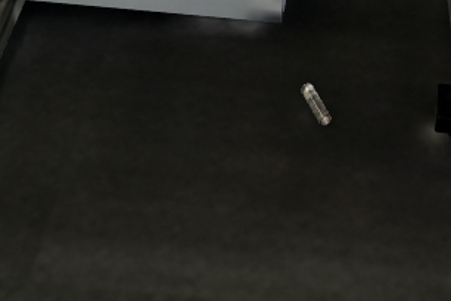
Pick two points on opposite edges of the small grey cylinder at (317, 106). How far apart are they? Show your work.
True span ~ 6.0 cm
Edge pixels: (304, 84), (327, 123)
Span in pixels = sqrt((327 - 304)**2 + (123 - 84)**2) = 45 px
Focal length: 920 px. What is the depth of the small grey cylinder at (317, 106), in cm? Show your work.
Depth = focal length * true span / span in pixels = 920 * 6.0 / 45 = 122.7 cm
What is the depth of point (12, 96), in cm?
114.1
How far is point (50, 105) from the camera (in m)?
1.135
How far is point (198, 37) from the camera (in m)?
1.221
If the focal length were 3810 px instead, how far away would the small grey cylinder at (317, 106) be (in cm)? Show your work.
Depth = focal length * true span / span in pixels = 3810 * 6.0 / 45 = 508.0 cm
